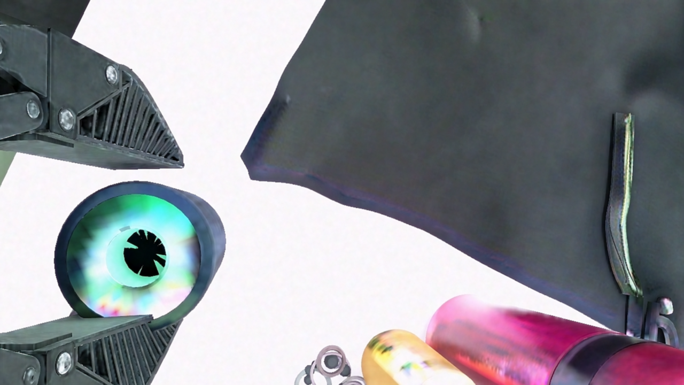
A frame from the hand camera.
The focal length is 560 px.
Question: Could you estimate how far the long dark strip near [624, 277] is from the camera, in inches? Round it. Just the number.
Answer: 17

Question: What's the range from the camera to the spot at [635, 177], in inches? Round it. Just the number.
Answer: 18

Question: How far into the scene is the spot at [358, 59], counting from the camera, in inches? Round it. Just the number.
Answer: 17

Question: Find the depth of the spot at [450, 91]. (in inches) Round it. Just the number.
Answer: 17

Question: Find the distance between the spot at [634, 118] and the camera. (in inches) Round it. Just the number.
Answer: 18

